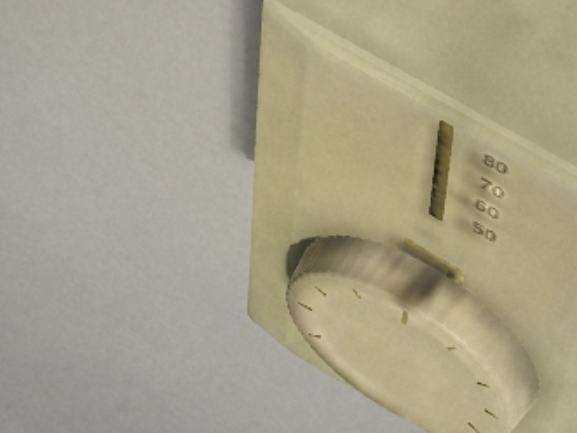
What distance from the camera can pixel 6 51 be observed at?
66.2 cm

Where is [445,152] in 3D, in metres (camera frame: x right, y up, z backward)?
(0.023, 0.009, -0.498)

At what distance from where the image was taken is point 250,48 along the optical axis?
0.603 metres

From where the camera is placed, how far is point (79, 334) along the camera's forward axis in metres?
0.766

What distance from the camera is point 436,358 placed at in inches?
21.30

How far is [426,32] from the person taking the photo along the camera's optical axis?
493mm

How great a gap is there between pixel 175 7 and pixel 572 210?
0.136 m

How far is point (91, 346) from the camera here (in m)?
0.768

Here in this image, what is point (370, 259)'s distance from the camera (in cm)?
53.4

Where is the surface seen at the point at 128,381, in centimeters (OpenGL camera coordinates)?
(-3.7, -3.8, -77.3)

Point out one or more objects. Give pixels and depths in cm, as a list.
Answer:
- thermostat dial (443, 381): 54.7 cm

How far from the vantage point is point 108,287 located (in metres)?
0.732

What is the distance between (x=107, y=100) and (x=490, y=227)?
161 millimetres

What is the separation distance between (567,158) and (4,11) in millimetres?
191

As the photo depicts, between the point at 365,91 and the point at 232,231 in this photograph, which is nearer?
the point at 365,91

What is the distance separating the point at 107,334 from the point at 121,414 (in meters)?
0.043

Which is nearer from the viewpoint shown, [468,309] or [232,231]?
[468,309]
